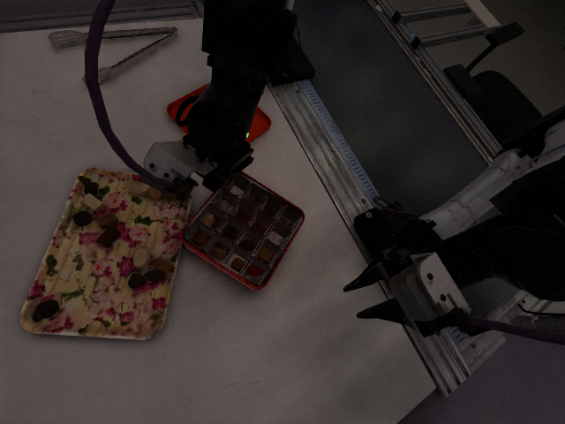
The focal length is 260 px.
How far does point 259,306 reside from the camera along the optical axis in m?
0.513

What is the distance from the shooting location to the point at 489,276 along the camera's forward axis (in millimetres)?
284

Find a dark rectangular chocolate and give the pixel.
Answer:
(111,238)

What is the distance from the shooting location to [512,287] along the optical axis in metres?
0.679

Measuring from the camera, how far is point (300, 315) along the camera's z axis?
525mm

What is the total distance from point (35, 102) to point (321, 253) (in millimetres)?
691

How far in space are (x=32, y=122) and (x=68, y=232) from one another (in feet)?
0.851

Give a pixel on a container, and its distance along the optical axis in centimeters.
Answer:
[252, 207], 53.0 centimeters

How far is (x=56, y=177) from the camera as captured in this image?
0.508 m

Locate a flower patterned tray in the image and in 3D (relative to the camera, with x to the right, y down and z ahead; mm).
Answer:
(75, 270), at (-366, 104, 459)

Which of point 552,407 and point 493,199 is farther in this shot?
point 552,407

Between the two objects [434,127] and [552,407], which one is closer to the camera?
[552,407]

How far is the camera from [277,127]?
2.199 ft

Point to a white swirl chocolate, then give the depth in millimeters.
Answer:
(140, 261), 475 millimeters

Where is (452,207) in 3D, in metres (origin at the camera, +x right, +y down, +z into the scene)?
(0.298, -0.009, 0.455)

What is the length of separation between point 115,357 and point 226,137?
42.9 centimetres

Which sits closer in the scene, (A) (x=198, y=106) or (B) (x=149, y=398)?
(A) (x=198, y=106)

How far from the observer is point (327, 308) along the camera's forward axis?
54.2 cm

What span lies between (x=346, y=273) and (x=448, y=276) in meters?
0.354

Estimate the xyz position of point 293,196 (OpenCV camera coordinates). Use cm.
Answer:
(2.6, -3.6, 61.3)

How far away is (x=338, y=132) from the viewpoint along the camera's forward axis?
0.713 m
